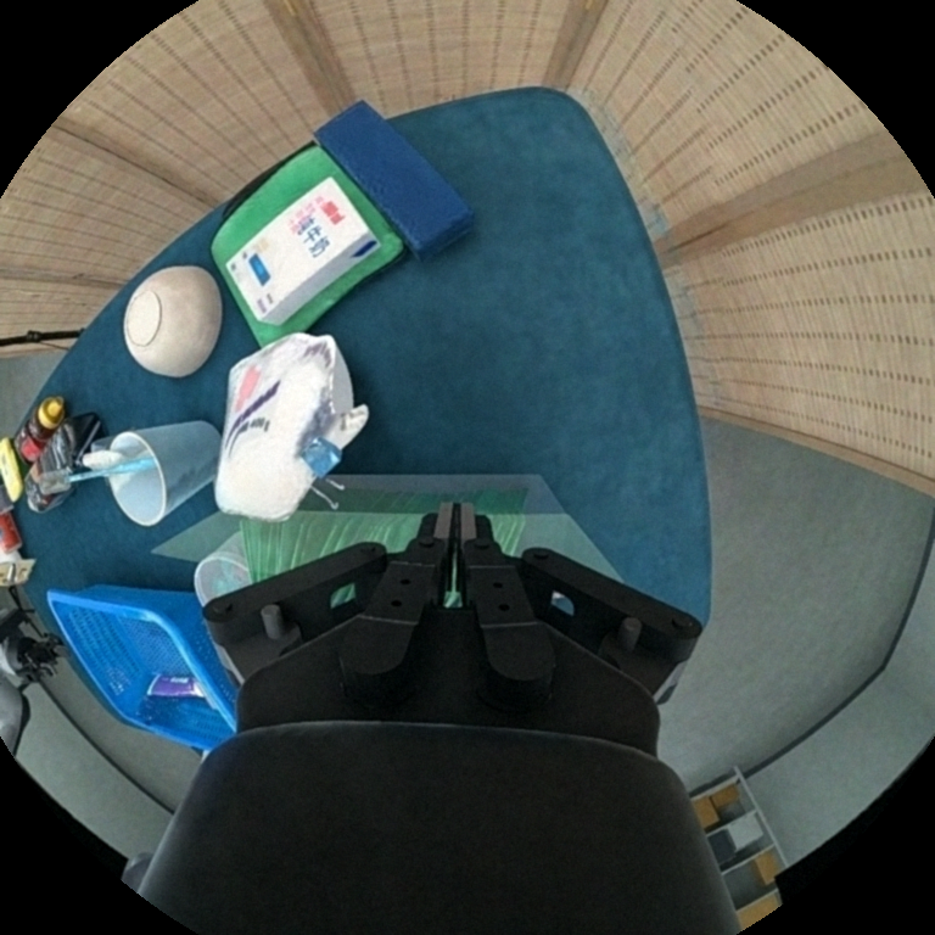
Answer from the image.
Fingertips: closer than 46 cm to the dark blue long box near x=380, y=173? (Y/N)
Y.

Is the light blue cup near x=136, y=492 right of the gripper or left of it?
Left.

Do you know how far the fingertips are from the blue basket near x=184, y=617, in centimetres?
36.9 cm.

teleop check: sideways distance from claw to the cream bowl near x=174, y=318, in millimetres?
Left: 250 mm.

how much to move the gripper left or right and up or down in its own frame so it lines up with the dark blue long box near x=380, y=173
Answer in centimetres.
Left: 6.3 cm; up: 23.0 cm.

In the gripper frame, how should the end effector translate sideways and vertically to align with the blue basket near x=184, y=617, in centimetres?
Left: 30.7 cm; down: 17.4 cm.

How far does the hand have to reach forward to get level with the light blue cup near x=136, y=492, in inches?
3.5 in.

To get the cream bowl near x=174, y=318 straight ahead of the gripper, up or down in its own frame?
Up.

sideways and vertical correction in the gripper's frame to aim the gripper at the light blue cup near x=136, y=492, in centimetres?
Left: 29.8 cm; down: 2.1 cm.

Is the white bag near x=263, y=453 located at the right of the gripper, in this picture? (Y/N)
N.

